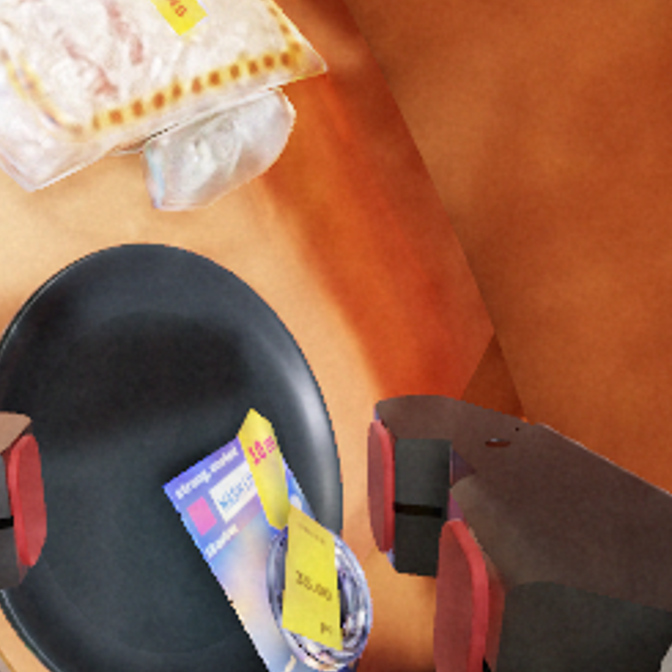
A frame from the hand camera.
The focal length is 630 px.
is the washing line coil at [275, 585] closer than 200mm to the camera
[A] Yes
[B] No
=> B
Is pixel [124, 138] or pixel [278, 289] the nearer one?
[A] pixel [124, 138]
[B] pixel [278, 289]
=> A
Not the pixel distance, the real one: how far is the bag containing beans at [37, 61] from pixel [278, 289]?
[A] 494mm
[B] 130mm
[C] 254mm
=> C
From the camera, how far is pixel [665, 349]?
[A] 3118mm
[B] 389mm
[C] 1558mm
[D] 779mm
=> D
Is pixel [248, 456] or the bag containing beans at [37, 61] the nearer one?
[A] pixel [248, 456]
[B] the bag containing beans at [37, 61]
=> B
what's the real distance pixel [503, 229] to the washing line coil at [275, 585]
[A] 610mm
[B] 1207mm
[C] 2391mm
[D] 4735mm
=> A
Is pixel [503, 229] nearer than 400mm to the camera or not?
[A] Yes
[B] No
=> B
